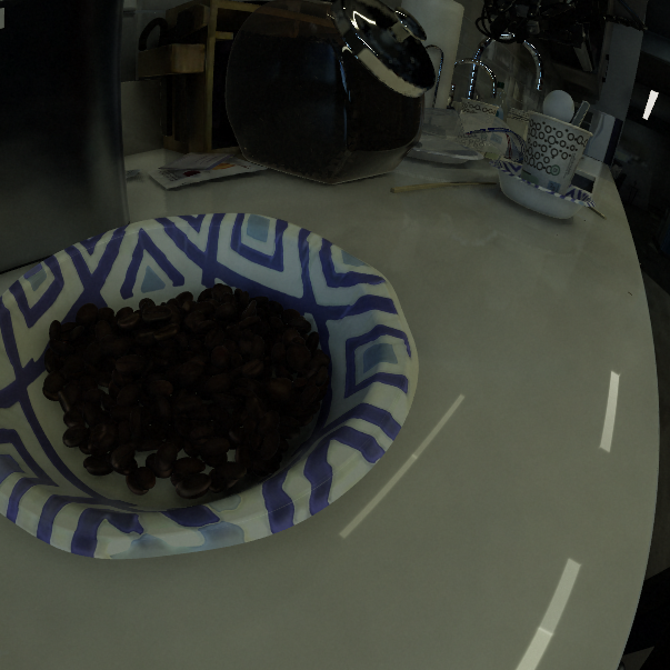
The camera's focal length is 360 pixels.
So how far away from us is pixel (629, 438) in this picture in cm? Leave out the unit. 12.4
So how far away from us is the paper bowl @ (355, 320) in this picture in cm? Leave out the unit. 12.3
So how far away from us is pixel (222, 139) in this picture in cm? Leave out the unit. 40.6
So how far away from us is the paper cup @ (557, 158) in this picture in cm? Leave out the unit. 33.3
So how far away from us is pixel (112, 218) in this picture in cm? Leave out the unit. 20.1
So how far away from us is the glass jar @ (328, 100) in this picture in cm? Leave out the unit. 26.3
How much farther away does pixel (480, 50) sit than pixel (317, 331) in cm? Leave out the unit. 66.6
